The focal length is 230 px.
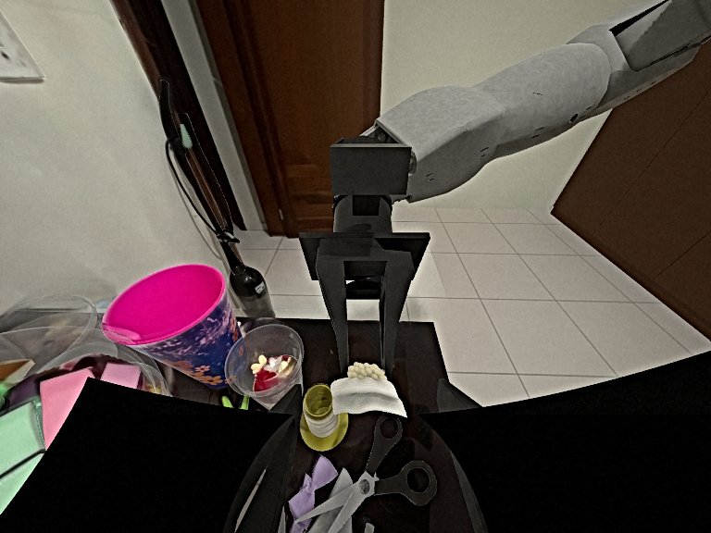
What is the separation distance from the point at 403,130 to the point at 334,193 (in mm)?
171

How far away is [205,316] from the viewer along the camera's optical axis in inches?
8.28

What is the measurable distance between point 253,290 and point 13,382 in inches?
31.98

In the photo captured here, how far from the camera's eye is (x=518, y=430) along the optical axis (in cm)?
1.4

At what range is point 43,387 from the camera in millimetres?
167

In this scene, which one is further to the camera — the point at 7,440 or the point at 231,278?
the point at 231,278

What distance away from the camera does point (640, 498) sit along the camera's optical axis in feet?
0.039

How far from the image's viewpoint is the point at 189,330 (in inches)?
7.95

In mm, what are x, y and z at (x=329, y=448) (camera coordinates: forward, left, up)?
(251, 29, -199)

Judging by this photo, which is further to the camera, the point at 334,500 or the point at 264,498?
the point at 334,500

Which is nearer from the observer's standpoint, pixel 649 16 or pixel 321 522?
pixel 321 522

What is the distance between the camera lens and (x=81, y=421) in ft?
0.036

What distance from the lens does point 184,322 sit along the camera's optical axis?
0.934 feet

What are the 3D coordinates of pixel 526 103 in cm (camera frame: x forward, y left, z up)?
(25.5, -18.9, 18.1)

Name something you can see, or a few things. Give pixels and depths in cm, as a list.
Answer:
- white pearl trimmed bow [372,380]: 12.4 cm
- black handled scissors [350,505]: 21.4 cm
- ribbon strip [324,525]: 20.8 cm
- lilac small bow [306,491]: 22.2 cm

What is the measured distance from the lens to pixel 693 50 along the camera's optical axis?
28.3 cm

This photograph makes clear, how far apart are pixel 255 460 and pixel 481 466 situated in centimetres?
8.1

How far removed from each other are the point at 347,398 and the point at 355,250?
0.097 m
